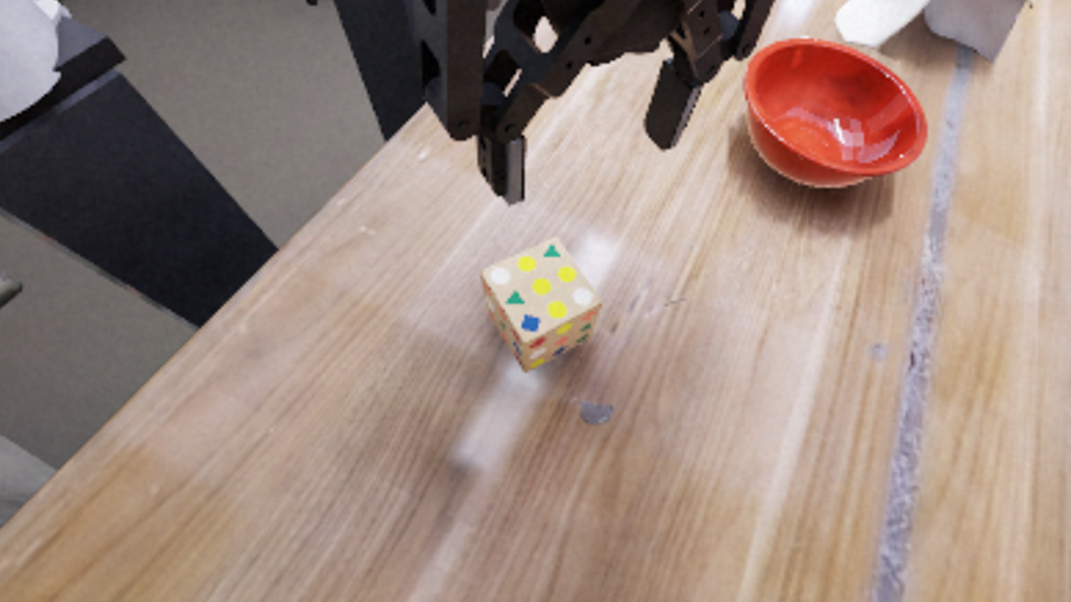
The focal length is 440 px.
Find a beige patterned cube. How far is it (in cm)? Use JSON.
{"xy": [567, 313], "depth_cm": 26.5}
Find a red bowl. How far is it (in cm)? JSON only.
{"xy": [851, 139], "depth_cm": 42.8}
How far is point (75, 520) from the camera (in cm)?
24.4
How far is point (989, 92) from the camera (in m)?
0.499
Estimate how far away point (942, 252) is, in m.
0.395
